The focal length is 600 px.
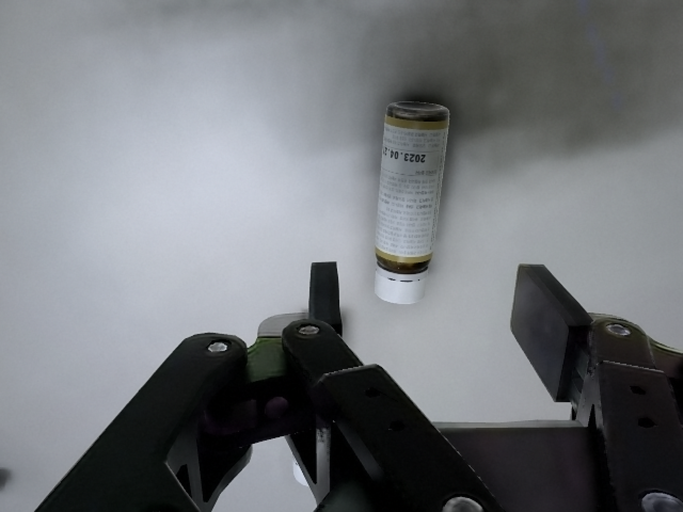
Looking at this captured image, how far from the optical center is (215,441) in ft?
0.394

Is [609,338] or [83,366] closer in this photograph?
[609,338]

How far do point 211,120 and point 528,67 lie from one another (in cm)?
12.5

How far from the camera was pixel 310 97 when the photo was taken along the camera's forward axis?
233mm

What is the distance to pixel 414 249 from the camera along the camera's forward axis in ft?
0.764

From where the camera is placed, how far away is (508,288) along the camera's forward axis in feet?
0.879

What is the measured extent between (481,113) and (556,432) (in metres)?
0.163

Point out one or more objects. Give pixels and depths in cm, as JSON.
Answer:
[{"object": "white bottle", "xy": [413, 191], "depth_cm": 22.4}]

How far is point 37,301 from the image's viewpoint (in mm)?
263

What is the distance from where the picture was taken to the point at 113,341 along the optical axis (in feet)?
0.892

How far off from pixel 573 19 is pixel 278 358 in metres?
0.179

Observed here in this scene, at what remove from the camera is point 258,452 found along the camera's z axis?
0.981ft

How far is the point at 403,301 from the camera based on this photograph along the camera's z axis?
0.797 ft

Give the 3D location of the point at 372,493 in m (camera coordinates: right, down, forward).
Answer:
(0.005, 0.034, 0.087)

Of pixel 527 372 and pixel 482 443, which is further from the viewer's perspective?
pixel 527 372

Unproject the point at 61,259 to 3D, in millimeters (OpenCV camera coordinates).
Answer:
(-120, 2, 256)

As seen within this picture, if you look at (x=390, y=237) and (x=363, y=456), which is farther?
(x=390, y=237)

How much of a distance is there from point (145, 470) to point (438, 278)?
0.193 m
